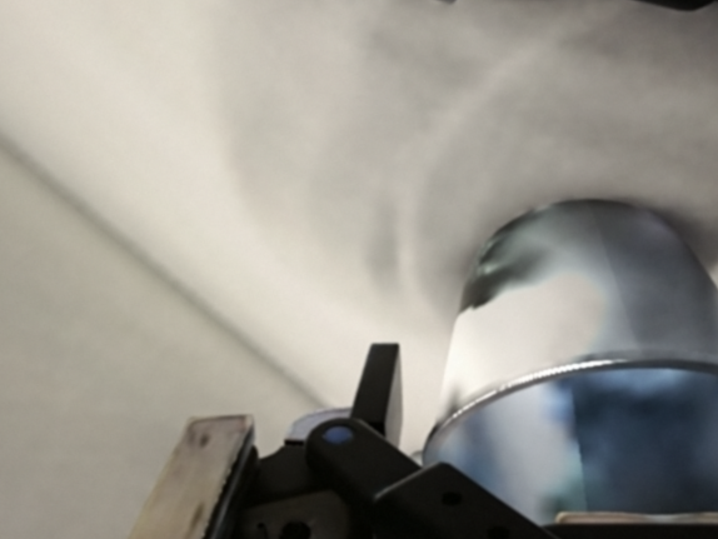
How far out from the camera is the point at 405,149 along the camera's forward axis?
0.474 ft

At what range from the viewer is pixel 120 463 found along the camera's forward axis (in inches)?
6.73

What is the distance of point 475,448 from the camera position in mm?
160

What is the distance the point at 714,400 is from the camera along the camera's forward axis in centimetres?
14.8

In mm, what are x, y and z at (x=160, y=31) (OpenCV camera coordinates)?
(-39, -49, 134)

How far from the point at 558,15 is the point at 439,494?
8.8cm

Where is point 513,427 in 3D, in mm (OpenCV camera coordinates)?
(44, 43, 170)

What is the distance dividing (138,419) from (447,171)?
0.342ft

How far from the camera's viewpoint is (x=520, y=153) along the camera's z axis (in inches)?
5.50

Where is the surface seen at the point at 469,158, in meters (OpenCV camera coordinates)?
(0.027, -0.026, 0.143)

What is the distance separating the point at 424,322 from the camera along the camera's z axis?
0.19m

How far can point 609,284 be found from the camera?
11.9 centimetres

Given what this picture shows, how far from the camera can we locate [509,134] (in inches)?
5.37

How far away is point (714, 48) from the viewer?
0.378 feet

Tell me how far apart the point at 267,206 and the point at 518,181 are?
0.212ft

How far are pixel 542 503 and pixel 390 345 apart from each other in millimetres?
59
